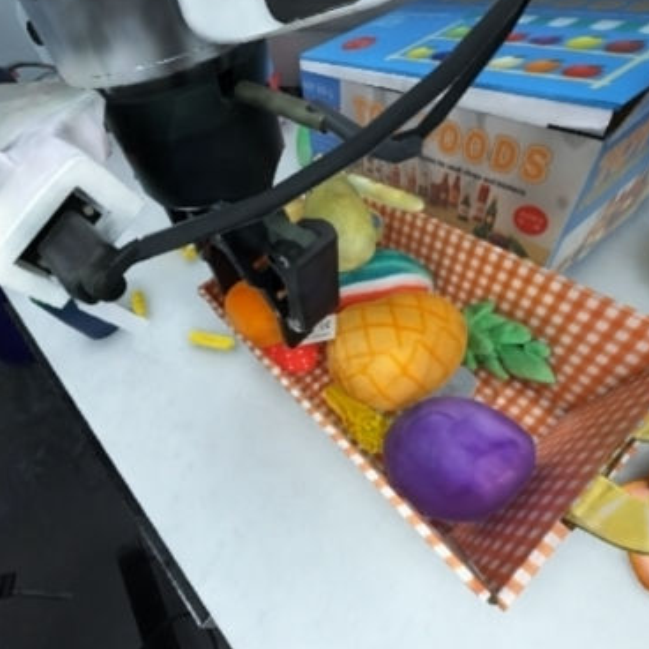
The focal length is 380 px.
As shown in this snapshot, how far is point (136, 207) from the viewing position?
9.3cm

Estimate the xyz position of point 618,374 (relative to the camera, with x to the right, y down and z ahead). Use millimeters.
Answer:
(174, 31, 272)

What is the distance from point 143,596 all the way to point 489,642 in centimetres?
95.9

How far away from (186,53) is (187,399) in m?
0.303

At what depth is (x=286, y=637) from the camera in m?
0.243

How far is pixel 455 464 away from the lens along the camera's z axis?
0.226 metres

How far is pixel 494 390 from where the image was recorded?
0.332m

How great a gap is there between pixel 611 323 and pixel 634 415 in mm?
62

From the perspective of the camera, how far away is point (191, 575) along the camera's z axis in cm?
26.5

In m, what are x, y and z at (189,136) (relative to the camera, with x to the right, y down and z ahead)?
(-0.054, -0.072, 0.139)

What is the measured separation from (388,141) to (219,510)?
0.289 m

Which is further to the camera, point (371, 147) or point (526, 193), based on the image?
point (526, 193)

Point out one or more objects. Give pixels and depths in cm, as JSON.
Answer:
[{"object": "purple toy", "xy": [466, 469], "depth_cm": 22.5}, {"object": "orange pineapple plush toy", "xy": [420, 351], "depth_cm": 25.6}]

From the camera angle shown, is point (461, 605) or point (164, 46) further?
point (461, 605)

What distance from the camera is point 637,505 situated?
183mm

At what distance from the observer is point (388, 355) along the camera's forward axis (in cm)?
25.3

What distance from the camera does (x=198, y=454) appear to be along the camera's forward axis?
0.320 metres
